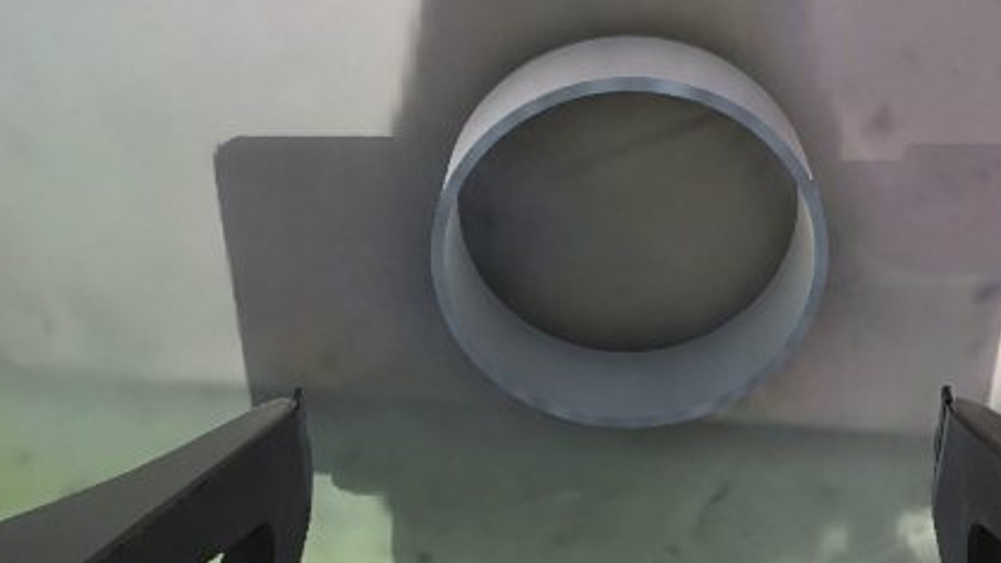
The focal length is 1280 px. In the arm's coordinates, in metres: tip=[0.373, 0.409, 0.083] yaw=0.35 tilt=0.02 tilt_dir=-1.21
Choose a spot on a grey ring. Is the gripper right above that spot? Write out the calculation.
Grey ring: at (719, 370)
Going straight down, the gripper lands at: (618, 244)
Offset right in the image: about 0.016 m
Offset up in the image: about -0.017 m
Image right, in the arm's axes = (cos(yaw), sin(yaw)) = (cos(0.35), sin(0.35)) = (0.939, 0.343)
Image up, in the arm's axes = (-sin(yaw), cos(yaw)) = (-0.343, 0.939)
Move = offset right * image right + offset up * image up = 0.016 * (0.939, 0.343) + (-0.017) * (-0.343, 0.939) = (0.021, -0.010) m
New position = tip + move = (0.373, 0.409) + (0.021, -0.010) = (0.394, 0.399) m
Length of the move = sqrt(0.021^2 + (-0.010)^2) = 0.023 m
Lined up (within 0.02 m)? 0.023 >= 0.02, so no
